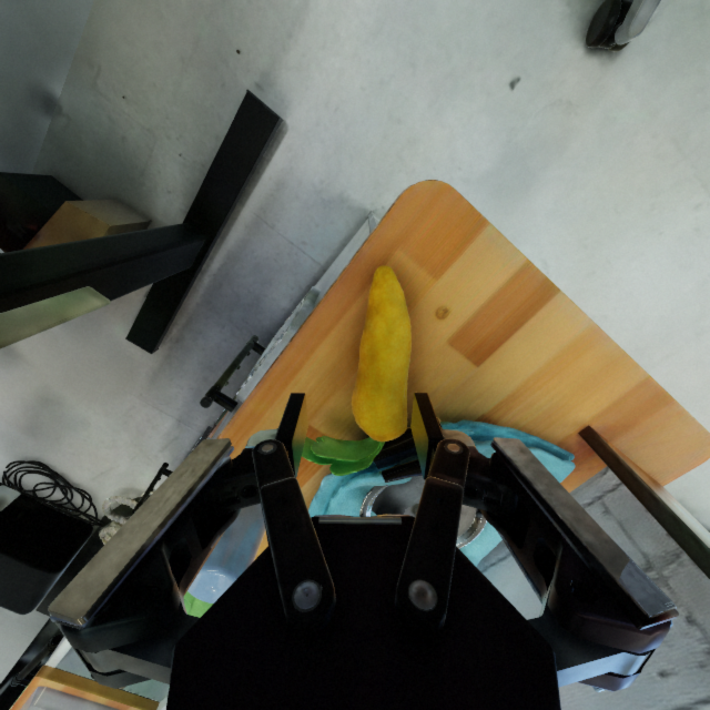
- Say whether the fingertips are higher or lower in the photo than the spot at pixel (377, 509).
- Higher
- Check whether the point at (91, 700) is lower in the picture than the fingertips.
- Yes
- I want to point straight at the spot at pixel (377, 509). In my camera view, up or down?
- Down
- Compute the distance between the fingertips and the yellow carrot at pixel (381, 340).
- ~3.6 centimetres
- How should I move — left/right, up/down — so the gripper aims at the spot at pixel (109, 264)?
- 31.8 centimetres to the left, then 1.6 centimetres up
